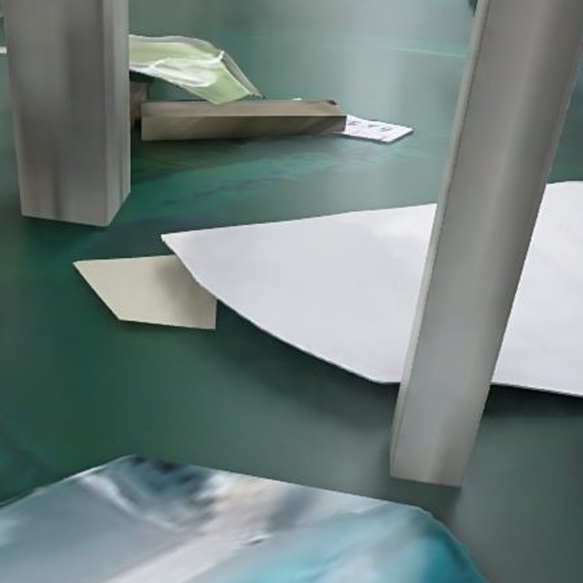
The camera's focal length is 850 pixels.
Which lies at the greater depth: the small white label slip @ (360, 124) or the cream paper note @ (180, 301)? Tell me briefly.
The farther one is the small white label slip.

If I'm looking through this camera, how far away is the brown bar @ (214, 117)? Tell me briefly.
61 cm from the camera.

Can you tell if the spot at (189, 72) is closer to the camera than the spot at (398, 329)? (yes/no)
no

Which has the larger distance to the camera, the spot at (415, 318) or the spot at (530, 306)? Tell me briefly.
The spot at (530, 306), it's more distant.

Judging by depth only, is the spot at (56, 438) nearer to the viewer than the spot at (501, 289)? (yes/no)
no

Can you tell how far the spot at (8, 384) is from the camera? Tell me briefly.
36 cm, roughly.

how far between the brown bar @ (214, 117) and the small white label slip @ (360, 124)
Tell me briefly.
Somewhere around 12 cm.

